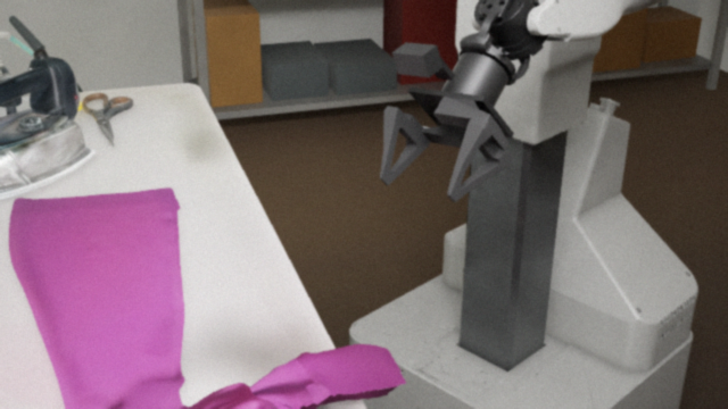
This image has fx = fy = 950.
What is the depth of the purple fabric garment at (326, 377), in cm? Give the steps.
Actual size: about 4.9 cm
Edges: (322, 351), (331, 403)
Apparent size = sqrt((331 - 322)^2 + (403 - 351)^2) = 53 px
Distance from the camera = focal length * actual size / apparent size = 950 * 4.9 / 53 = 87.8 cm
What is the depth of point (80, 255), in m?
1.109
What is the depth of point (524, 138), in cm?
151.3
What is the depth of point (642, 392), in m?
1.722
